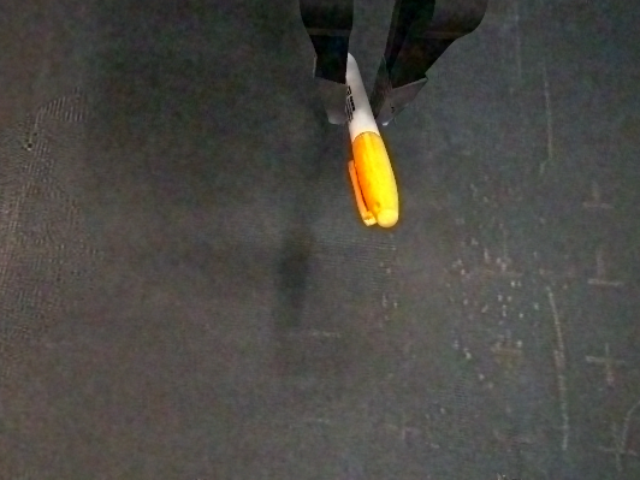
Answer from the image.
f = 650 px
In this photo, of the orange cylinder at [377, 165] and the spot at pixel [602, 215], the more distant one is the spot at pixel [602, 215].
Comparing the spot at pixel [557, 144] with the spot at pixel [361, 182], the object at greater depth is the spot at pixel [557, 144].
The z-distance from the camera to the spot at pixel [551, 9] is 382 millimetres.
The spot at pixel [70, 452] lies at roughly 312 millimetres from the camera.
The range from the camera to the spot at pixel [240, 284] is 335 millimetres.
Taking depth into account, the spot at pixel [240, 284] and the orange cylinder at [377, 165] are 121 millimetres apart.
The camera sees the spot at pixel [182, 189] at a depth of 349 millimetres.
